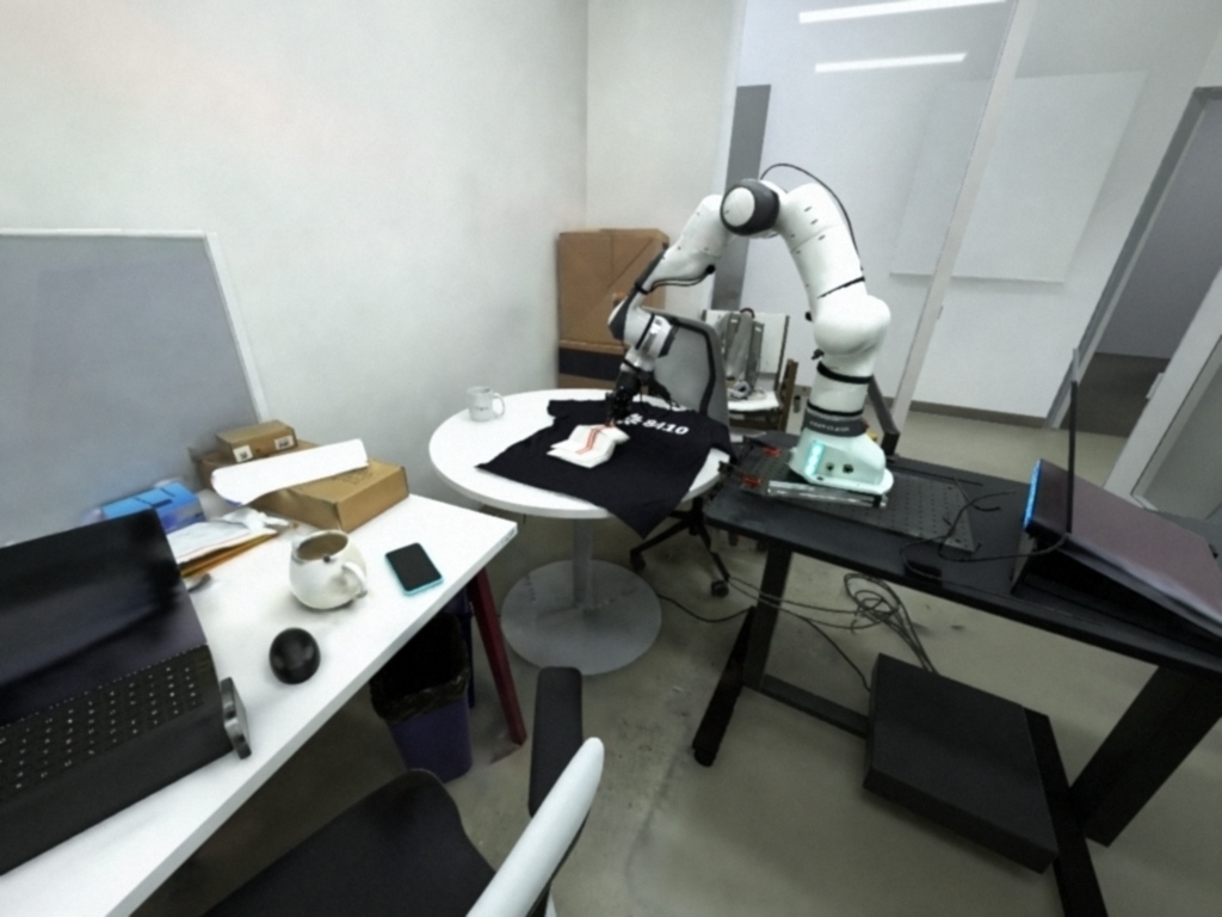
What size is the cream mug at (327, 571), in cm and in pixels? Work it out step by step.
Physical span ≈ 13.0 cm
Endpoints: (315, 533), (338, 605)
Span in the image = √((338 - 315)² + (605 - 533)²) = 76 px
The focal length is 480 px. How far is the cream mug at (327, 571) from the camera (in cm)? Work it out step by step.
Depth = focal length · physical span / span in the image = 480 · 13.0 / 76 = 82.1 cm
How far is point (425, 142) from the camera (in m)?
1.588
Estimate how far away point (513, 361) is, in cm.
231.9
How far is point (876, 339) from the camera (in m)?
0.982
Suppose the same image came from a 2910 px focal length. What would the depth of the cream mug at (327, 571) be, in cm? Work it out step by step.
Depth = focal length · physical span / span in the image = 2910 · 13.0 / 76 = 497.8 cm
